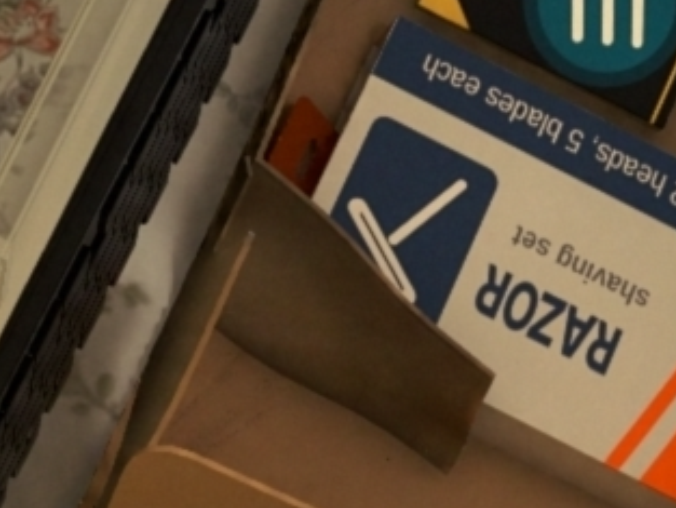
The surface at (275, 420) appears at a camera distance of 131 centimetres.
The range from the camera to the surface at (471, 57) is 133 centimetres.
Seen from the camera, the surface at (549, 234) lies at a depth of 132 centimetres.
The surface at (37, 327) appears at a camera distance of 117 centimetres.
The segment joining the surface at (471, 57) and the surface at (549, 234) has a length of 6 centimetres.
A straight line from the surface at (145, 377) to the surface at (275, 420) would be 10 centimetres long.
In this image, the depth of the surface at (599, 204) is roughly 133 centimetres.
